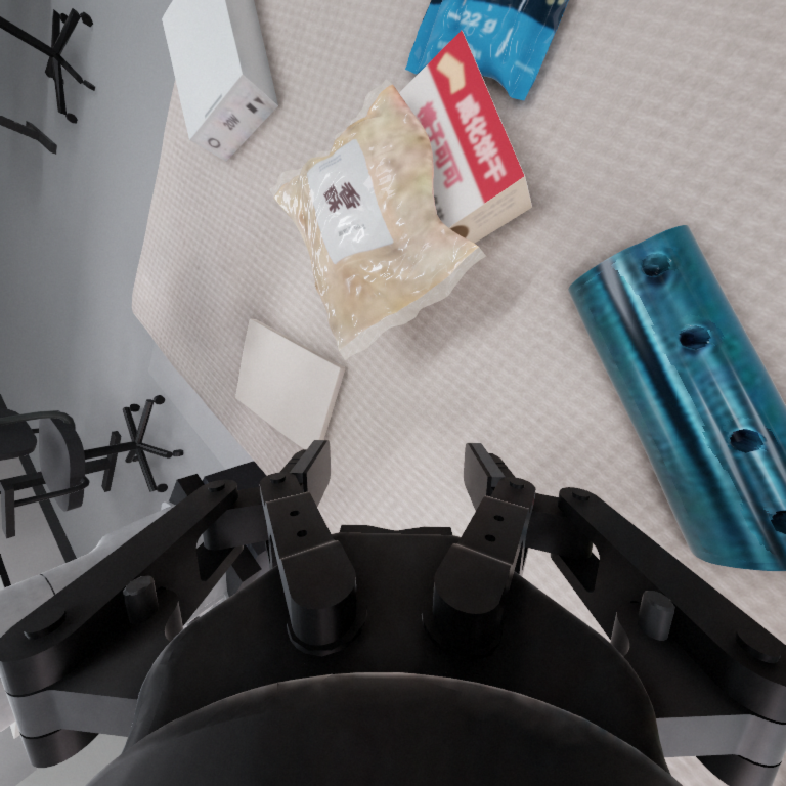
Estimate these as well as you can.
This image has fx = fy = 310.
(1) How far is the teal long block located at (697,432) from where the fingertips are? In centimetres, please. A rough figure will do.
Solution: 15 centimetres
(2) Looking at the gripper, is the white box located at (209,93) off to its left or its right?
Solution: Left
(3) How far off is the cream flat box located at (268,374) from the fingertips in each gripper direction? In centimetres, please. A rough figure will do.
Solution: Left 14 centimetres, up 1 centimetre, forward 19 centimetres
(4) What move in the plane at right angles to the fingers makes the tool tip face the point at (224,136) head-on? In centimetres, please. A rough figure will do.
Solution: Left 18 centimetres, up 26 centimetres
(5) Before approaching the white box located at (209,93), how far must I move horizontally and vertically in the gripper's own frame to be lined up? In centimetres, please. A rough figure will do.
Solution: Left 18 centimetres, up 28 centimetres
